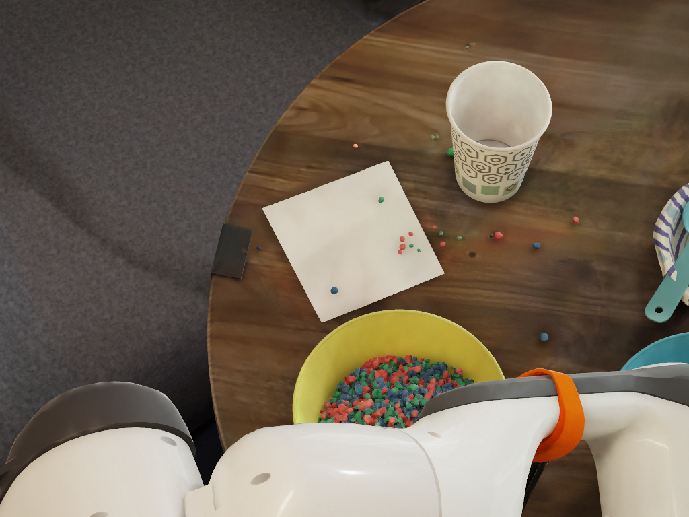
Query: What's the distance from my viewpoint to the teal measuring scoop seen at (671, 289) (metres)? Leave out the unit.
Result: 1.90
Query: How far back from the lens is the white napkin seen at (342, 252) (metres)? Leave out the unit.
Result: 1.95
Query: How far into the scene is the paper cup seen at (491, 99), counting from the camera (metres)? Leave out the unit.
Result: 1.95
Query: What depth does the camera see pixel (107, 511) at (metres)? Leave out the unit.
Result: 1.25
